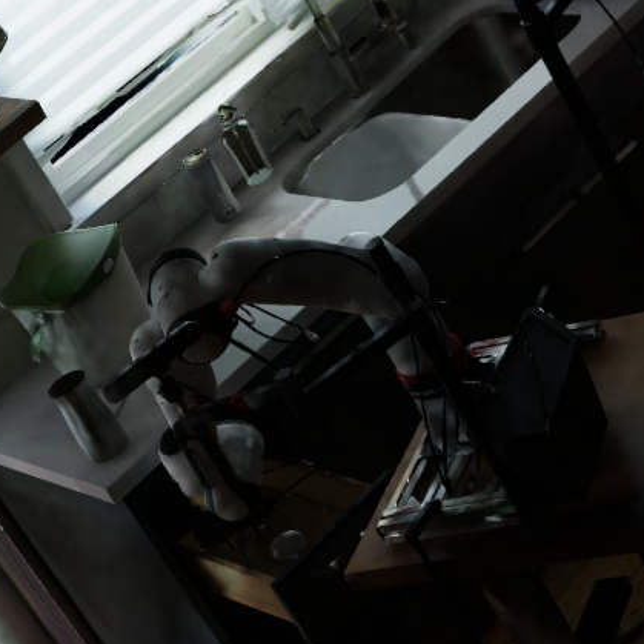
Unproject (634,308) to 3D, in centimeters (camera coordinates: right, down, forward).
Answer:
(65.7, -3.0, 505.3)

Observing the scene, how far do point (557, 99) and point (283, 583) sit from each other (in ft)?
4.110

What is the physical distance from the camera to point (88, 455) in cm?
442.4

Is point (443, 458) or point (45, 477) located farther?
point (45, 477)

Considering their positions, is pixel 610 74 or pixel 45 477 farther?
pixel 610 74

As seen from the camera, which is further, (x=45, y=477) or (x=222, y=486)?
(x=45, y=477)

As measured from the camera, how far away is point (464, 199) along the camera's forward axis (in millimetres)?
4755

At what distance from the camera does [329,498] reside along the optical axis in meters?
4.507

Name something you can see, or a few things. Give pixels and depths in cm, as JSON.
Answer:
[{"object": "metal container", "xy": [108, 444], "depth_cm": 439.4}, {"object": "soap bottle", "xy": [242, 137], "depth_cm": 504.0}]

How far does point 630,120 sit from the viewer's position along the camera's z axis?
16.357 feet

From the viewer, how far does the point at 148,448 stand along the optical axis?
4.379m

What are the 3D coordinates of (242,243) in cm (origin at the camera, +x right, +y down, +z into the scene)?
(-13.0, -12.7, 392.8)

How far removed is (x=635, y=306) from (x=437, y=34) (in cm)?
76.2

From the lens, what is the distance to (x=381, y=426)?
4697 mm

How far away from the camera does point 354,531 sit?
4265mm

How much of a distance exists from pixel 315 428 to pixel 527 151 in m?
0.729

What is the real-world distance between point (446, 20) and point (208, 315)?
1.647 meters

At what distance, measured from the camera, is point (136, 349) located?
4.001 metres
